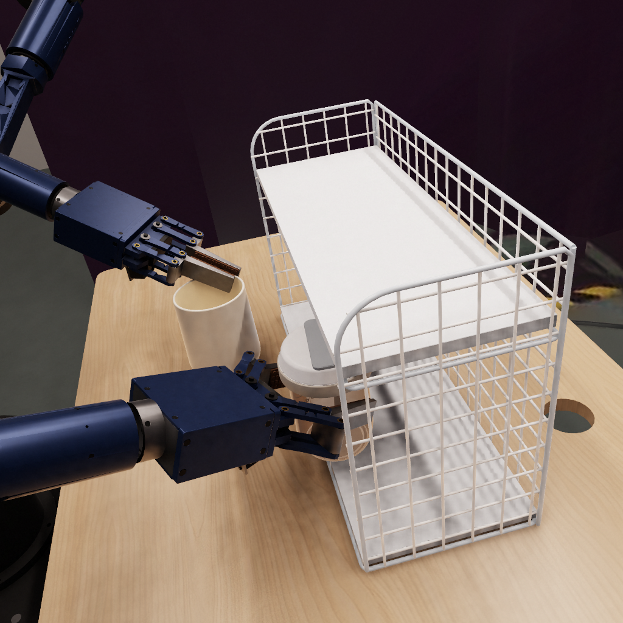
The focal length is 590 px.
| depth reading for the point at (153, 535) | 522 mm |
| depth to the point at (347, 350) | 347 mm |
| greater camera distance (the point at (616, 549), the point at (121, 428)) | the point at (616, 549) |
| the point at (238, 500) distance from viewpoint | 542 mm |
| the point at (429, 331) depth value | 352 mm |
